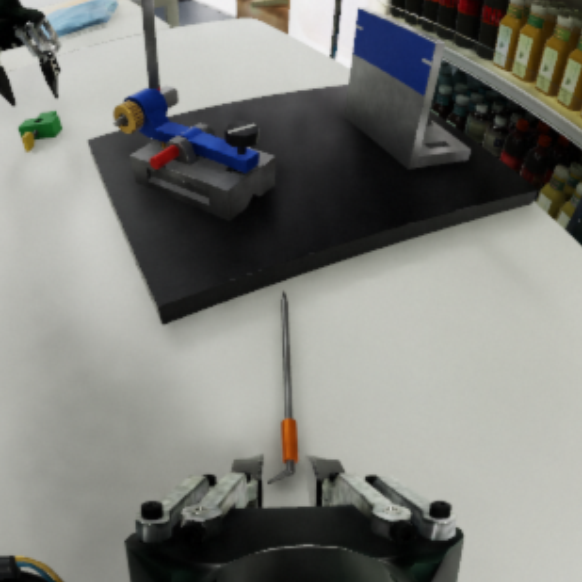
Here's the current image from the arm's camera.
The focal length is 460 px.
### Is it the scriber at pixel (x=289, y=437) or the rocker at pixel (x=225, y=147) that's farther from the camera? Reply in plain English.
The rocker, it's more distant.

### Is it the bracket at pixel (x=400, y=61) or the spot at pixel (x=200, y=255) that's farther from the camera? Reply in plain English.
The bracket at pixel (x=400, y=61), it's more distant.

### Is it the spot at pixel (x=27, y=181) or the blue folded cloth at pixel (x=102, y=6) that's farther from the camera? Reply in plain English.
The blue folded cloth at pixel (x=102, y=6), it's more distant.

### Is it the spot at pixel (x=4, y=460) or the spot at pixel (x=249, y=172) that's farther from the camera? Reply in plain English.
The spot at pixel (x=249, y=172), it's more distant.

### Is it the spot at pixel (x=394, y=511) or the spot at pixel (x=172, y=16) that's farther from the camera? Reply in plain English.
The spot at pixel (x=172, y=16), it's more distant.

